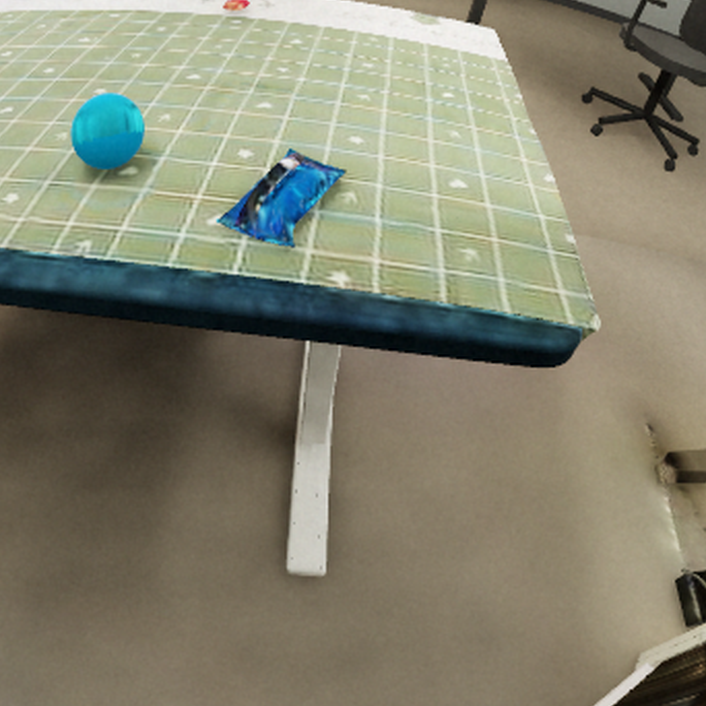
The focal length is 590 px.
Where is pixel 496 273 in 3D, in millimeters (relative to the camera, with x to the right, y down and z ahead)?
(111, -62, 442)

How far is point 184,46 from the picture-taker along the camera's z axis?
2.128 ft

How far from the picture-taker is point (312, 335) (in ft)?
1.32

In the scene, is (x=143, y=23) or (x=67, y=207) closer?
(x=67, y=207)

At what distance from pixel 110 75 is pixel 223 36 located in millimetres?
177

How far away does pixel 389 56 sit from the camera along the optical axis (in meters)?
0.70

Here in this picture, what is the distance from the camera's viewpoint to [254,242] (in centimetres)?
42.8

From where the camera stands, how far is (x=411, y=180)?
1.670ft

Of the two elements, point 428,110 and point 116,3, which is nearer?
point 428,110

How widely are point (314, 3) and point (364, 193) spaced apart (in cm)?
53.5

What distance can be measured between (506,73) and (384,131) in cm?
29.4

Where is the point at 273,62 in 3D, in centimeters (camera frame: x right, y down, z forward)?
(-10.5, -34.3, 63.9)

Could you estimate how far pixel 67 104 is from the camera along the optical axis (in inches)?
20.97

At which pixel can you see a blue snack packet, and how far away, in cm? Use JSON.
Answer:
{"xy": [310, 180], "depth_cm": 46.0}

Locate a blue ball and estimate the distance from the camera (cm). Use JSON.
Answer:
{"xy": [108, 118], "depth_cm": 42.3}

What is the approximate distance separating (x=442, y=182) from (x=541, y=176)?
0.12 metres

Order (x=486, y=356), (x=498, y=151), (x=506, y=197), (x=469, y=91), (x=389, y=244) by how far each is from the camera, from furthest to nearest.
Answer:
1. (x=469, y=91)
2. (x=498, y=151)
3. (x=506, y=197)
4. (x=389, y=244)
5. (x=486, y=356)

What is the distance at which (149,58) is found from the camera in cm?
61.7

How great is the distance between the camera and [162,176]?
46.7 centimetres
